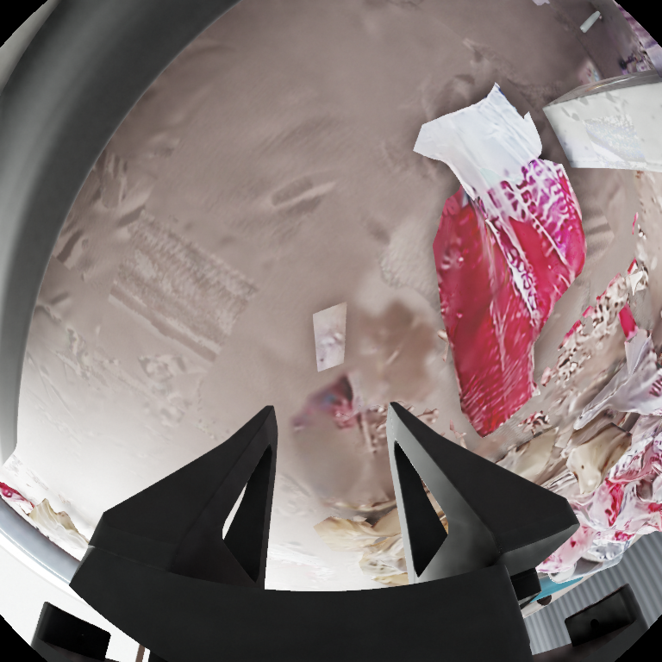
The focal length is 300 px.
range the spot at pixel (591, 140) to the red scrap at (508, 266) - 0.10m
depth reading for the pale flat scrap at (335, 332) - 0.18m
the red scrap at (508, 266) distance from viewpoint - 0.15m
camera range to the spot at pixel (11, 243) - 0.07m
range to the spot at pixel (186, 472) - 0.06m
